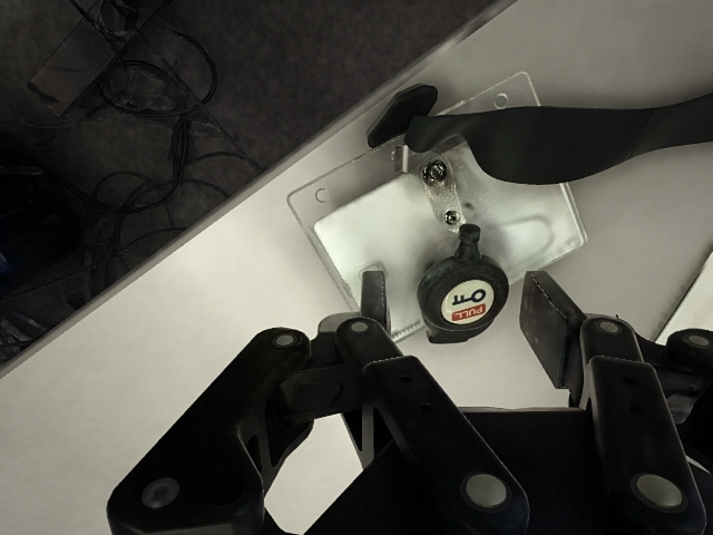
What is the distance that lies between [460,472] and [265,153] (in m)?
0.89

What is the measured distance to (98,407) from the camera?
0.22 m

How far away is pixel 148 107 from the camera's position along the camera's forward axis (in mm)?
864

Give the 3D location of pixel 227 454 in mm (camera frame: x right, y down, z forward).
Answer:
(-22, 32, 82)

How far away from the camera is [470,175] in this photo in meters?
0.17

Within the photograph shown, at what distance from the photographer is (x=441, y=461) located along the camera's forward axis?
0.247 feet

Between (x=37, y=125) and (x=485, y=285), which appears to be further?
(x=37, y=125)

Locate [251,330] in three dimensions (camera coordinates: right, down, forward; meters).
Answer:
(-0.043, 0.026, 0.200)

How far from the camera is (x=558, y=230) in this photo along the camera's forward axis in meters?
0.17

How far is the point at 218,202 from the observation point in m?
0.95

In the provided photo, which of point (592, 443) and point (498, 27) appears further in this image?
point (498, 27)

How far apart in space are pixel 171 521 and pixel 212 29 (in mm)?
907

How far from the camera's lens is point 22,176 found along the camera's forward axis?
34.61 inches

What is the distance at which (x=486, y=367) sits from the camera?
8.01 inches

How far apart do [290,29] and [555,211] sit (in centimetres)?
78.2

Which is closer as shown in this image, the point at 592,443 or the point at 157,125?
the point at 592,443

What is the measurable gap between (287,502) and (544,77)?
21.4cm
